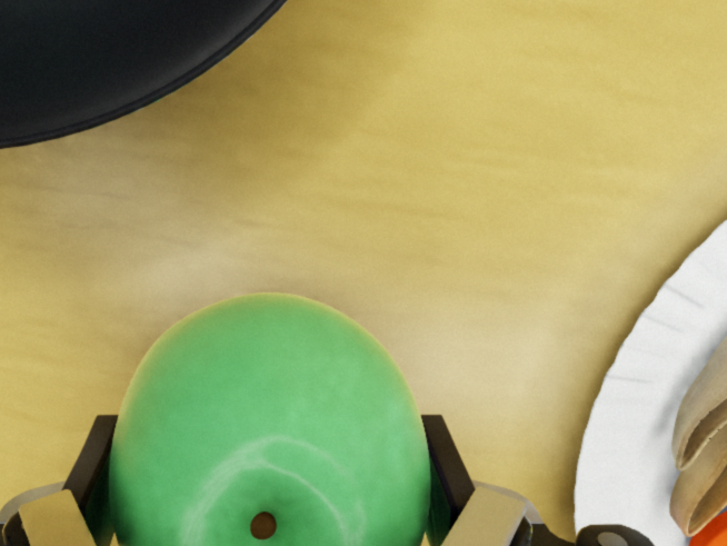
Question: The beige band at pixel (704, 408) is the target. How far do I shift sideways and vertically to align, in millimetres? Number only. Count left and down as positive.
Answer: [-121, -1]

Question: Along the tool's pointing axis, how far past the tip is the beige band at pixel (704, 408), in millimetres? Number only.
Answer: 9

